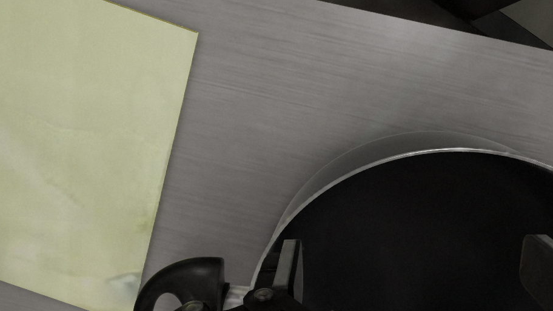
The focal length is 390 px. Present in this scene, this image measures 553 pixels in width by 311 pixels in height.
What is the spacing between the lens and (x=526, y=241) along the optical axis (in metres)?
0.135

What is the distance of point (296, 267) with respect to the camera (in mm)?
124

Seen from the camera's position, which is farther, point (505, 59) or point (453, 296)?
point (453, 296)

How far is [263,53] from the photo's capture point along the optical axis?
30.7 centimetres

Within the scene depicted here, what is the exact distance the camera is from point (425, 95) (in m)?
0.291

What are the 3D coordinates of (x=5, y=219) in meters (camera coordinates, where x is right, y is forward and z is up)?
(-0.246, 0.379, -0.059)

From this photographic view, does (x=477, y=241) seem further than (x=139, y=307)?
Yes

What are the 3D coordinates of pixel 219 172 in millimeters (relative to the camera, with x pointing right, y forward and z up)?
(-47, 334, -15)

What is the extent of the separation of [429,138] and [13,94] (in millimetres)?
335

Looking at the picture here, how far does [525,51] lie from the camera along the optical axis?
27.2 centimetres

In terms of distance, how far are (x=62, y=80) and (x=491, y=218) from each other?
0.367 m

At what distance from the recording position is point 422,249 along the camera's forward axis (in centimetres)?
31.2

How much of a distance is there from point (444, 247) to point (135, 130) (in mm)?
276

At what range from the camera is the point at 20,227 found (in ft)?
1.240

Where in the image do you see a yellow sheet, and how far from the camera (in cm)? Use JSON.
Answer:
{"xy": [34, 181], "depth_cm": 36.5}

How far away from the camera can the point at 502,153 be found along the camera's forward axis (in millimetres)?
189

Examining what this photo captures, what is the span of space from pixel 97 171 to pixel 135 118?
0.201ft

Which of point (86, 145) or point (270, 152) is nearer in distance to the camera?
point (270, 152)
